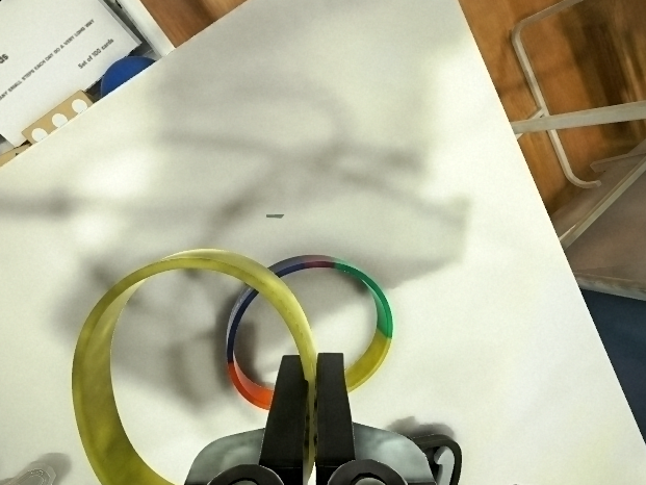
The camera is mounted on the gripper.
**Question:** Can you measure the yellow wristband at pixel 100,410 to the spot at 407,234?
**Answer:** 0.12 m

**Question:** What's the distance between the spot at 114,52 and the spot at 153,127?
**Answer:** 0.23 m

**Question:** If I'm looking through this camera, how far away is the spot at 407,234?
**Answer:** 0.15 m

